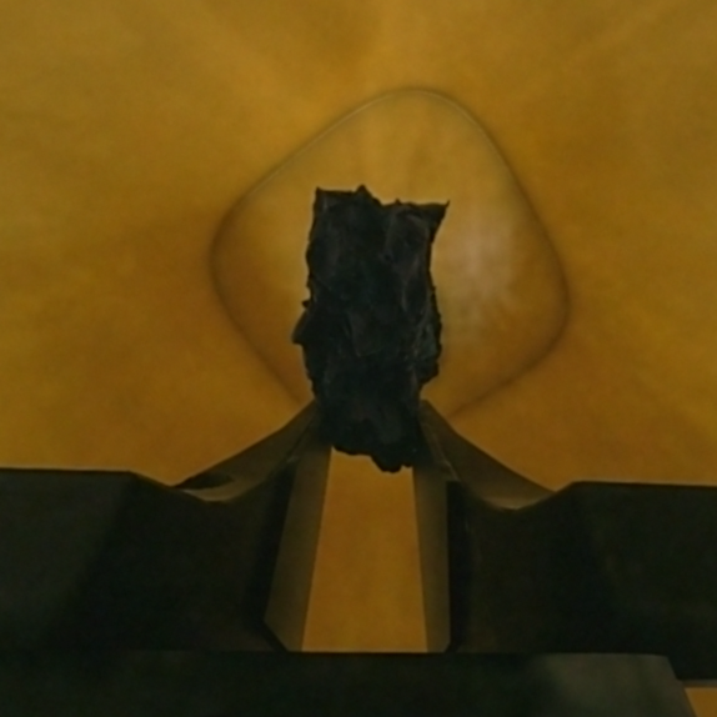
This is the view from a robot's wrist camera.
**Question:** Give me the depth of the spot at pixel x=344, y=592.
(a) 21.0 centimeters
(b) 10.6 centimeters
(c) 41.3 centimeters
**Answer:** (a) 21.0 centimeters

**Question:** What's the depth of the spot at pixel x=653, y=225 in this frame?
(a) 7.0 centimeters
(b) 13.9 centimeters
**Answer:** (b) 13.9 centimeters

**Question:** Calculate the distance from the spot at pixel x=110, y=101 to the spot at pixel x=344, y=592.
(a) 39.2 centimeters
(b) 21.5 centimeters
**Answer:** (b) 21.5 centimeters

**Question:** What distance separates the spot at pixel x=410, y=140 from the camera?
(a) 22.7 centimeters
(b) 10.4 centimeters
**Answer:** (a) 22.7 centimeters

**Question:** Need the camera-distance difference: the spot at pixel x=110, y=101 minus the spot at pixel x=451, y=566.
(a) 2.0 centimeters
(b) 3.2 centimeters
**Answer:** (b) 3.2 centimeters

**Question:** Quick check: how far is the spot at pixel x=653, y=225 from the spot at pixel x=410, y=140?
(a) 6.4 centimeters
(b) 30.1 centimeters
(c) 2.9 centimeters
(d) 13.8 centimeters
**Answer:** (d) 13.8 centimeters

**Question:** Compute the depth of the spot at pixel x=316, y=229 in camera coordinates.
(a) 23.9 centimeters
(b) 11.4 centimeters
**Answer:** (b) 11.4 centimeters

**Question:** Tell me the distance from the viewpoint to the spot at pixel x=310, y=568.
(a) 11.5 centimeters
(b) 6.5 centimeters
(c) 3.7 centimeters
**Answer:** (a) 11.5 centimeters

